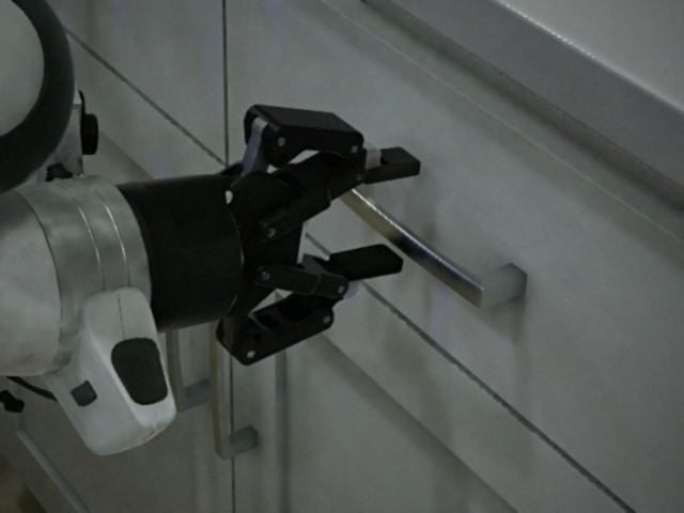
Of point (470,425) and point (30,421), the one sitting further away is point (30,421).
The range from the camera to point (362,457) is 43.5 in.
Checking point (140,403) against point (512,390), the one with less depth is point (140,403).
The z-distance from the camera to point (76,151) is 33.2 in.
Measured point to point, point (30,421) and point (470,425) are 32.7 in apart.
